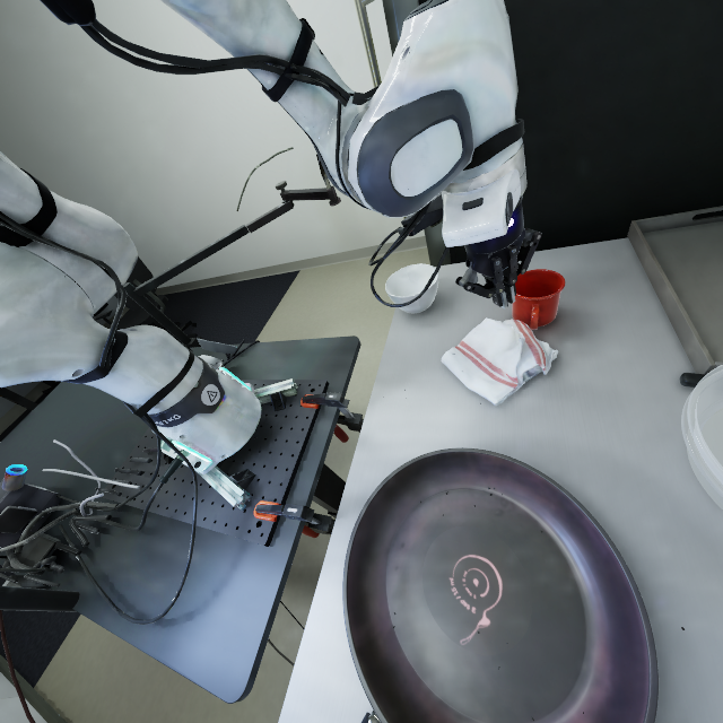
Let me know whether the tea towel exceeds 0.4 metres in width. No.
What's the z-distance of the tea towel from the camera (m)? Roughly is fine. Roughly 0.54 metres.
